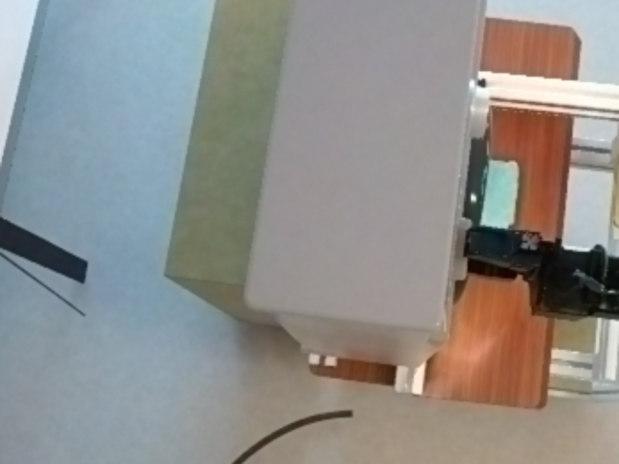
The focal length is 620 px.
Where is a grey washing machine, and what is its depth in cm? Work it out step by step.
Pixel: (380, 124)
Edge pixels: (278, 90), (467, 112)
Apparent size = √((467 - 278)² + (112 - 90)²) = 190 px
True size ≈ 14.1 cm
Distance from the camera = focal length · true size / apparent size = 620 · 14.1 / 190 = 46.0 cm
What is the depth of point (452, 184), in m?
0.449
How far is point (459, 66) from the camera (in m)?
0.463
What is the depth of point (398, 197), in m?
0.449
